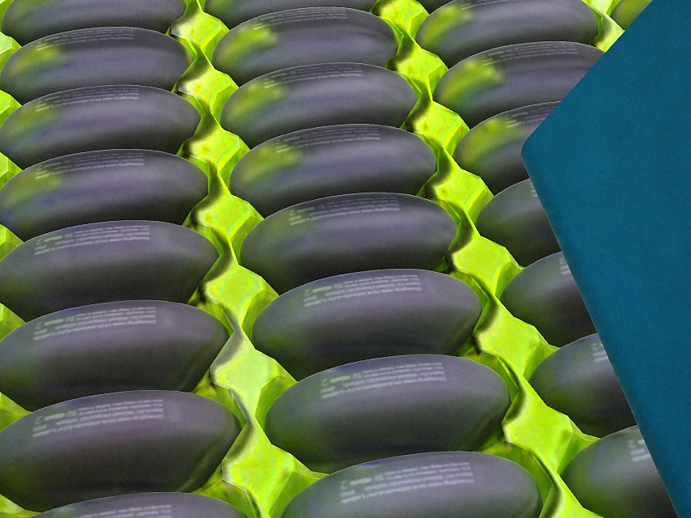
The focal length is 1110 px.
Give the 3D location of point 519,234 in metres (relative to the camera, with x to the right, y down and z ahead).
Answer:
(0.054, -0.008, 0.343)

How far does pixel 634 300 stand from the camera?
0.170 meters

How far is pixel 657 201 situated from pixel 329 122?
0.216 metres

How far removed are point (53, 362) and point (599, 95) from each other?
181mm

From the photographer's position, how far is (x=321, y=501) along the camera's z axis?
0.278 meters

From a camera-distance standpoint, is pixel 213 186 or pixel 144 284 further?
pixel 213 186

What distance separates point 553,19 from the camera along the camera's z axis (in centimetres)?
40.2

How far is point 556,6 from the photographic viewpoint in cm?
40.3

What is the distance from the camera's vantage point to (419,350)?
320 millimetres

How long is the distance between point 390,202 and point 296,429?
81 millimetres

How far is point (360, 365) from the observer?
0.302 meters

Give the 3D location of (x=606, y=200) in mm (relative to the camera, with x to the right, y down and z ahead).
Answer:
(41, -9, 176)

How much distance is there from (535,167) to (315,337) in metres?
0.133

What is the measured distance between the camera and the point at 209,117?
14.88 inches

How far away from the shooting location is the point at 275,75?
0.375 meters

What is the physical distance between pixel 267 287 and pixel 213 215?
33 mm

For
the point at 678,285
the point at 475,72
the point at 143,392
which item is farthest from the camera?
the point at 475,72

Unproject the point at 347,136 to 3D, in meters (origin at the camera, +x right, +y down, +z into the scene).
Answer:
(0.001, -0.039, 0.356)

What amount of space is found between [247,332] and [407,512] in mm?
82

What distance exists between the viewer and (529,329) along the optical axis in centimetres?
32.2

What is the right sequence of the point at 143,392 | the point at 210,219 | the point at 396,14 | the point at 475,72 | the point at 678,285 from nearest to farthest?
1. the point at 678,285
2. the point at 143,392
3. the point at 210,219
4. the point at 475,72
5. the point at 396,14

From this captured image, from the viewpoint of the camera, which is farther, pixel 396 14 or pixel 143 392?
pixel 396 14

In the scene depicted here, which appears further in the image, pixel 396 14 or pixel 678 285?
pixel 396 14
